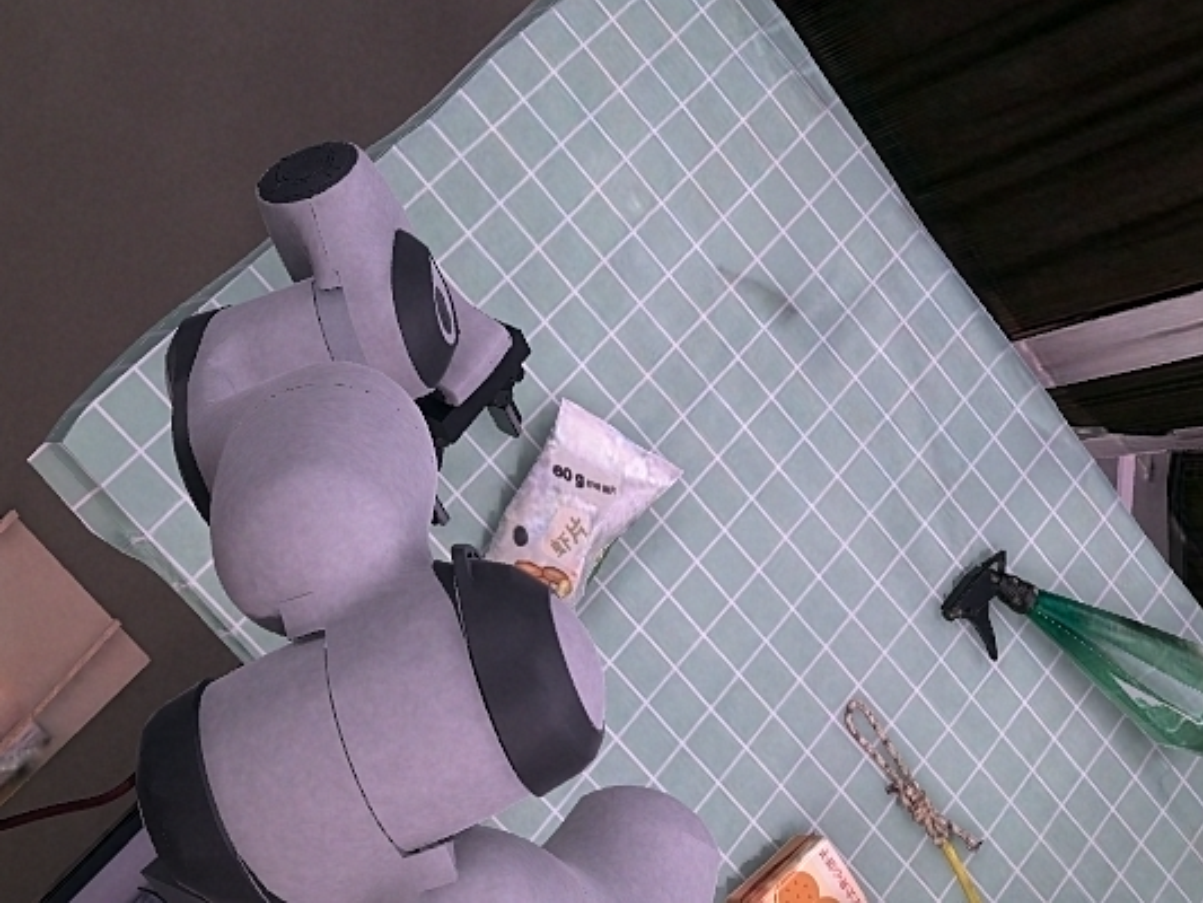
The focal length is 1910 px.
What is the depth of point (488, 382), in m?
1.330
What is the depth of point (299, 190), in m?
1.210
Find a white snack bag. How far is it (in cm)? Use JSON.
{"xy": [603, 466], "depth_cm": 152.5}
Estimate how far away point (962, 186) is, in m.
2.118
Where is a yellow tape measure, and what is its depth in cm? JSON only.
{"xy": [926, 818], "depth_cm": 167.0}
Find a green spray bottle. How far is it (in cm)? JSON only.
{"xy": [1199, 694], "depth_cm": 173.6}
